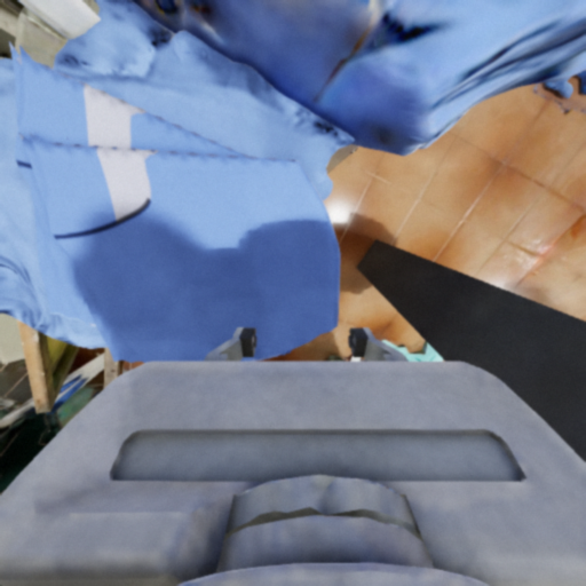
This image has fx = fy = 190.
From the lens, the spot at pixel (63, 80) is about 19 cm away.
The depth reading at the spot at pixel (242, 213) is 23 cm.
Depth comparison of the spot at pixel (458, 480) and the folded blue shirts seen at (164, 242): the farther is the folded blue shirts seen at (164, 242).
